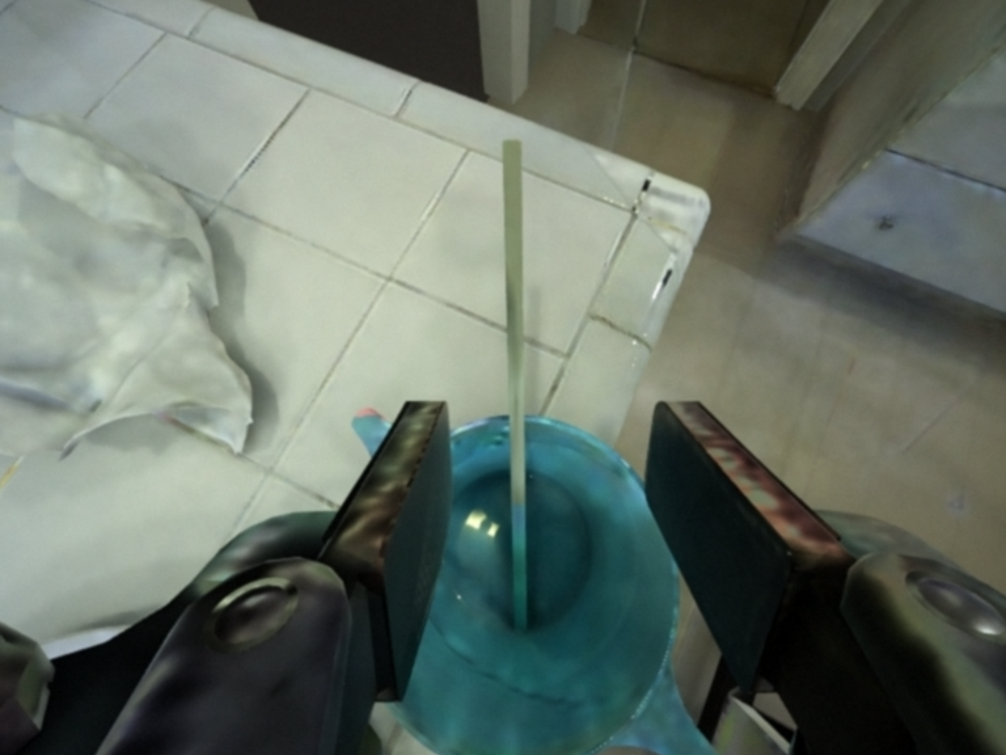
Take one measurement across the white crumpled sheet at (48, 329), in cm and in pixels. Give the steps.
Real size ≈ 14.7 cm
Opposite edges: (48, 113), (48, 449)
Size in the image = 449 - 113 = 336 px
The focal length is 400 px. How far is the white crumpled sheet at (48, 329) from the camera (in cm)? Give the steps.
Distance = focal length · real size / size in the image = 400 · 14.7 / 336 = 17.5 cm
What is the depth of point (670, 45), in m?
1.49
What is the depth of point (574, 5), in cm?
142.9
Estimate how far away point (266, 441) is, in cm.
19.5
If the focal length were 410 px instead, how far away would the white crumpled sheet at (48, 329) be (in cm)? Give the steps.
Distance = focal length · real size / size in the image = 410 · 14.7 / 336 = 17.9 cm
